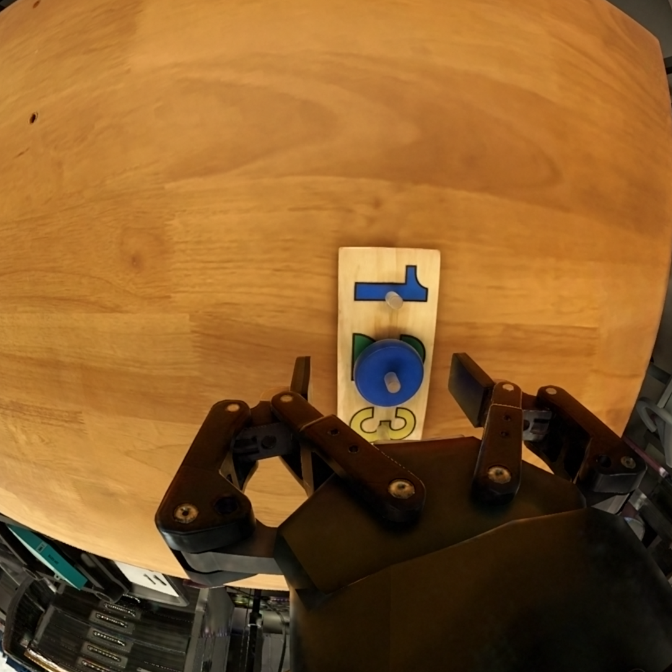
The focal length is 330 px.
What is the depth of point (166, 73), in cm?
13.1
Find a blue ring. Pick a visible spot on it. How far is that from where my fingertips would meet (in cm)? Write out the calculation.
Where the fingertips would meet: pixel (380, 366), depth ≈ 17.0 cm
Blue ring: pixel (369, 376), depth ≈ 17.2 cm
Forward = object depth − fingertip depth = 17.2 − 17.0 = 0.2 cm
Right of the fingertips ≈ -0.6 cm
Down from the fingertips ≈ 0.5 cm
Distance = √(forward² + right² + down²) = √(0.2² + (-0.6)² + 0.5²) = 0.8 cm
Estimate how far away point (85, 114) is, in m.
0.132
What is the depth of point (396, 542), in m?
0.060
